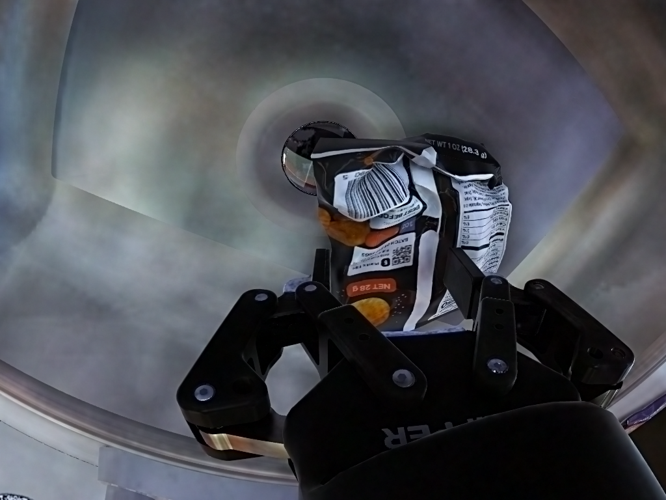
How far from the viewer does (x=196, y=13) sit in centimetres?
11.3

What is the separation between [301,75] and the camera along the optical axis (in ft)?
0.454

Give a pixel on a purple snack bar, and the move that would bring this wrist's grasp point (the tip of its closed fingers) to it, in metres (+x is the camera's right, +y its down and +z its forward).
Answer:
[642,415], offset (0.326, 0.184, 0.048)

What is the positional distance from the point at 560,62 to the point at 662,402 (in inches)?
16.21

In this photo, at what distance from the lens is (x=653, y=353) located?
12.7cm

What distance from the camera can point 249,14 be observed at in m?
0.117

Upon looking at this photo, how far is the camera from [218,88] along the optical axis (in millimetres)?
138

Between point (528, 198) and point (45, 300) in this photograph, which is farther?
point (528, 198)

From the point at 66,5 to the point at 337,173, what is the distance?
16.8cm

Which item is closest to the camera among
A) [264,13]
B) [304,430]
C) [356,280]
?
[304,430]

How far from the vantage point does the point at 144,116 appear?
0.140 m

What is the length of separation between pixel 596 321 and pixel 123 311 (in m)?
0.232

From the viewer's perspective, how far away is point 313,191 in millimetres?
184

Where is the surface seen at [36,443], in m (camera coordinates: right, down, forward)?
(-0.261, 0.171, 0.167)

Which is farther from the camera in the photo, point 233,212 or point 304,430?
point 233,212

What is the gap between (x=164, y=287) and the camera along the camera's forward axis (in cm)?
18.5

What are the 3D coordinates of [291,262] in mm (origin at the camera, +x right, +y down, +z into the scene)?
(-26, 8, 205)

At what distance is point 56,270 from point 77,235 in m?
0.027
